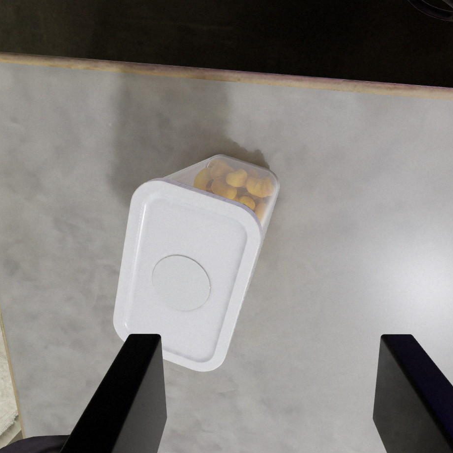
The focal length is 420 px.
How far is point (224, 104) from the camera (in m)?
0.437
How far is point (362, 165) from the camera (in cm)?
43.1
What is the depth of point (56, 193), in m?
0.520
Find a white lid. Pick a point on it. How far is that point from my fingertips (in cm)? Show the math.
Where the fingertips would meet: pixel (271, 367), depth ≈ 9.4 cm
White lid: pixel (173, 261), depth ≈ 33.5 cm
Ahead = object depth − fingertip depth = 33.5 − 9.4 = 24.1 cm
Right of the fingertips ≈ -6.7 cm
Down from the fingertips ≈ -1.9 cm
Straight-line distance = √(ahead² + right² + down²) = √(24.1² + (-6.7)² + (-1.9)²) = 25.1 cm
